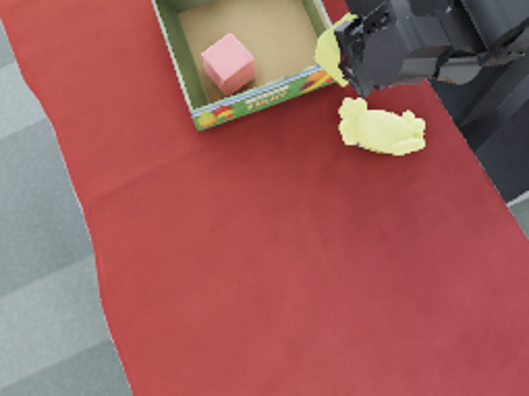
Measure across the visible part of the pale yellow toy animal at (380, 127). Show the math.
Real size ≈ 12.4 cm
Endpoints: (340, 117), (422, 139)
Apparent size = √((422 - 340)² + (139 - 117)²) = 85 px
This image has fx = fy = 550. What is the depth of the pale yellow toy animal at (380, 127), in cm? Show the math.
Depth = focal length × real size / apparent size = 550 × 12.4 / 85 = 80.2 cm
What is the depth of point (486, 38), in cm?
52.0
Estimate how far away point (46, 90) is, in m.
0.962
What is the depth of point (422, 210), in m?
0.813
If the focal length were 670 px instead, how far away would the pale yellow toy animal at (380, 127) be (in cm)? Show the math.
Depth = focal length × real size / apparent size = 670 × 12.4 / 85 = 97.7 cm
